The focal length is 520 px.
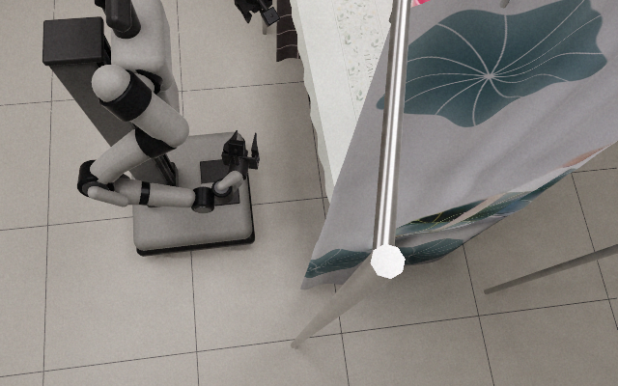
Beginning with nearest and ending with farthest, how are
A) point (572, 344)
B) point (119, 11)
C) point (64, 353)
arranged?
point (119, 11)
point (64, 353)
point (572, 344)

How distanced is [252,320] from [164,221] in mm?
549

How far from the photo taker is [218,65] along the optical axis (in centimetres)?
252.4

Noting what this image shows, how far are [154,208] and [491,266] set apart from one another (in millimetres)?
1469

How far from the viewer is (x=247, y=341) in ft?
6.994

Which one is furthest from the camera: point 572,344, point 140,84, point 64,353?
point 572,344

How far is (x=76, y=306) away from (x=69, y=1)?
4.972 feet

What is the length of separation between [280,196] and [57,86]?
46.51 inches

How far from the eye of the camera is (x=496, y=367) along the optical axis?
7.094 feet

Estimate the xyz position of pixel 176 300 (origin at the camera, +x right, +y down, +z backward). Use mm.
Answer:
(-556, 451, -2164)

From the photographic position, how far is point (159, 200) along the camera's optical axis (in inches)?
54.41

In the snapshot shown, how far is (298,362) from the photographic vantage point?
2118 millimetres

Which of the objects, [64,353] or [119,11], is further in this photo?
[64,353]

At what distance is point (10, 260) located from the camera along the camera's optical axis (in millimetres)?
2173

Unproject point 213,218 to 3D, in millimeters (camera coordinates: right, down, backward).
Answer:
(-384, 103, -2085)

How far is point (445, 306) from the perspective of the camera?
2.228 m

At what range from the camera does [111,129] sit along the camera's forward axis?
4.784ft

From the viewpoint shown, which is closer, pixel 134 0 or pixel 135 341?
pixel 134 0

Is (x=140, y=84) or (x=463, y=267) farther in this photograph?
(x=463, y=267)

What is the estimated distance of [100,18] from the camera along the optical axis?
3.795ft

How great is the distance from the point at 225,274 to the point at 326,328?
19.18 inches

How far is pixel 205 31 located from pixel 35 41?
814 millimetres

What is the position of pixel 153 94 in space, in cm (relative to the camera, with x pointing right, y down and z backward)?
(-34.3, -21.8, -113.6)
